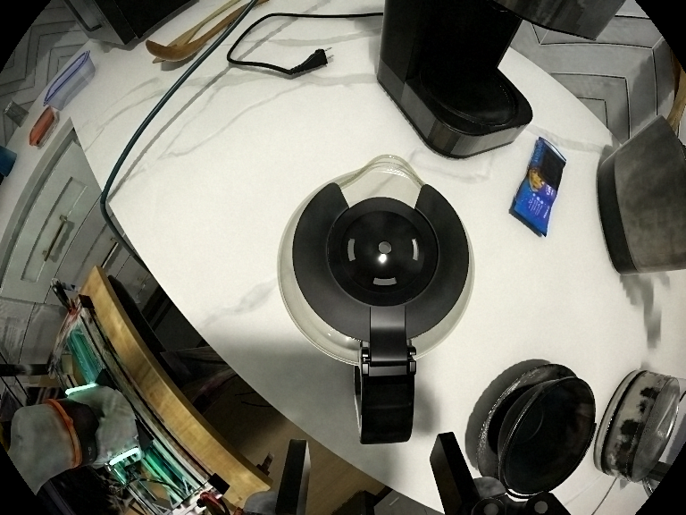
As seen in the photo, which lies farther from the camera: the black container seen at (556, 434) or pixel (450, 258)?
black container seen at (556, 434)
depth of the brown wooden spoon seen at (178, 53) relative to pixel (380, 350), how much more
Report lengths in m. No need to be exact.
0.16
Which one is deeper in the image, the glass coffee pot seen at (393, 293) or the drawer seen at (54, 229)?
drawer
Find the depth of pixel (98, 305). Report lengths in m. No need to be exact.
0.41
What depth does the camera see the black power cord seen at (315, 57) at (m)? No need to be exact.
0.27
